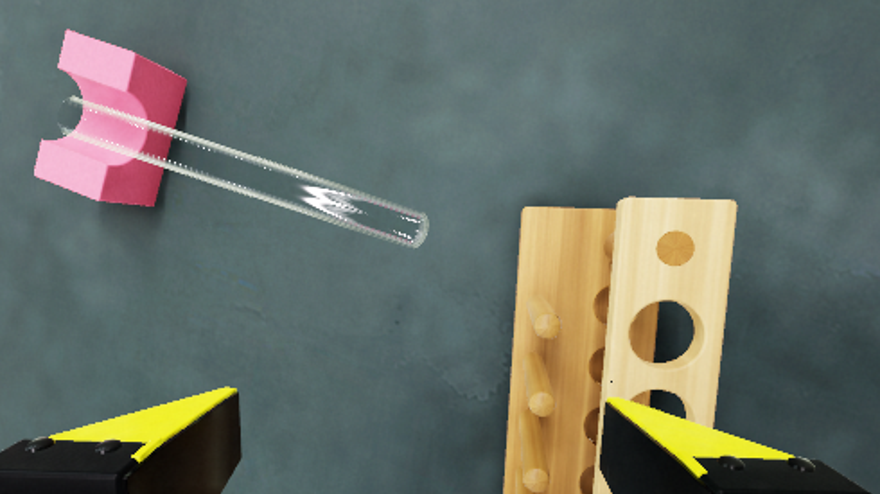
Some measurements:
fingers closest to the wooden test tube rack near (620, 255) or the clear test tube near (164, 141)	The wooden test tube rack
left-right and up-down from the gripper's centerline to point (69, 220)	22.4 cm left; 4.8 cm up
point (618, 101) depth along approach from the jaw tips	13.5 cm
wrist-cam end effector alignment to point (618, 101)	9.5 cm right; 10.7 cm up
